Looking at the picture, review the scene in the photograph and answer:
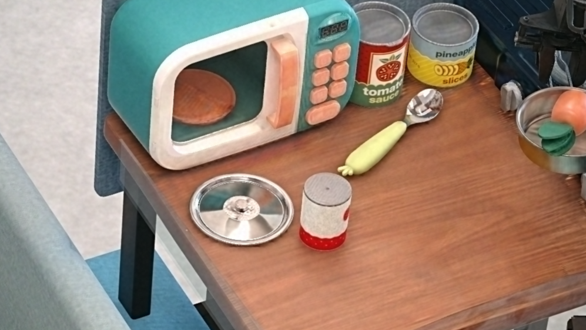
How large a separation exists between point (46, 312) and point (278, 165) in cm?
33.3

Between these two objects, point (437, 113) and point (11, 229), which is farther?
point (437, 113)

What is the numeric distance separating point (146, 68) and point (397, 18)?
29.0cm

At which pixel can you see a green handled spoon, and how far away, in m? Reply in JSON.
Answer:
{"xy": [429, 105], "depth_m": 2.962}

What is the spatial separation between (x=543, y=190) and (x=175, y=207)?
35.7 centimetres

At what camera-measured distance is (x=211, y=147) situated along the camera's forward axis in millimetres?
2870

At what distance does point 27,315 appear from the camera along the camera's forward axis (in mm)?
2705

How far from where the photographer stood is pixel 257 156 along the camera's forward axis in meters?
2.90

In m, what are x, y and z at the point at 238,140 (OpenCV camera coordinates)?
(-0.052, -0.023, 2.885)

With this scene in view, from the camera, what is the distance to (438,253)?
2.82 meters

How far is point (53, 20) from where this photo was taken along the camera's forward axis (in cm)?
409.9

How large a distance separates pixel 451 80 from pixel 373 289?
30.3cm

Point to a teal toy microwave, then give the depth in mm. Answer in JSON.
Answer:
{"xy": [201, 76], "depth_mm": 2819}

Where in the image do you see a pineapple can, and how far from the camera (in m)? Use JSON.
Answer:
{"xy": [440, 37], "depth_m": 2.974}

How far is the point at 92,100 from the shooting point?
3.98 metres

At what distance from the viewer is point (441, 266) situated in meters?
2.81

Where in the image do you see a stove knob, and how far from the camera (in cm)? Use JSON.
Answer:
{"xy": [510, 90], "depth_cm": 295.3}

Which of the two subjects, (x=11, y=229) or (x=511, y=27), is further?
(x=511, y=27)

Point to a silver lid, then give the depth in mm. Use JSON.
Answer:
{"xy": [255, 196], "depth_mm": 2852}

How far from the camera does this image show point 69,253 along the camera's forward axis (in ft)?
8.72

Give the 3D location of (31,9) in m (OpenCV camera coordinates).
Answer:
(-0.358, -0.213, 4.114)
